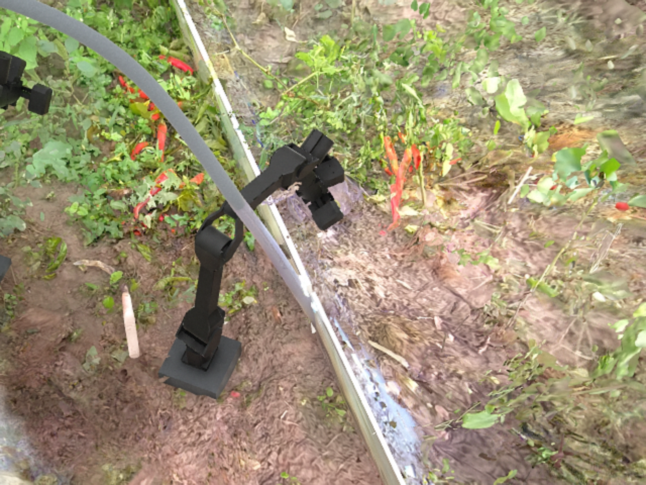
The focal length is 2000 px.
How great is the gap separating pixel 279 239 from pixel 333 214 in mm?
191

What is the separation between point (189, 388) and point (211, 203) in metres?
0.451

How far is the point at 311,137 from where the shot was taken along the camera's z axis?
4.315 metres

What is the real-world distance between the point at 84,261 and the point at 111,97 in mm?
449

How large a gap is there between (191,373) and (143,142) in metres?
0.662

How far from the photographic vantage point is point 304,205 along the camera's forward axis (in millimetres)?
4624

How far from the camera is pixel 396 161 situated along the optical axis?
474.5cm

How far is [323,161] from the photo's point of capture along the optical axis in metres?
4.396

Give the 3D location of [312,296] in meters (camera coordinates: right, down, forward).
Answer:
(-0.023, 0.117, 4.323)

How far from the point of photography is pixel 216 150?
15.645 ft

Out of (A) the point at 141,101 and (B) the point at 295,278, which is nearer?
(B) the point at 295,278

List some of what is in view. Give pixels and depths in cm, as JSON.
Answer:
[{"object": "red pepper", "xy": [407, 159], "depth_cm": 471.3}, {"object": "pale wooden handle", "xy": [130, 335], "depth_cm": 451.1}, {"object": "grey post", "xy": [254, 223], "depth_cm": 403.3}]

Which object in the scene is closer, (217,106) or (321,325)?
(321,325)

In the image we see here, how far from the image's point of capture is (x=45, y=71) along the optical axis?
16.171 feet

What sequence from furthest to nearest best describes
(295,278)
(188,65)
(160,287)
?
(188,65) > (160,287) > (295,278)

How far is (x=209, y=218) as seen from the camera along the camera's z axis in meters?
4.171

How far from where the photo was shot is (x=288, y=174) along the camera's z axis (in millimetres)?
4230

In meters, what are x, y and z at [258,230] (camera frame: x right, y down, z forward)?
(-0.130, -0.024, 4.058)
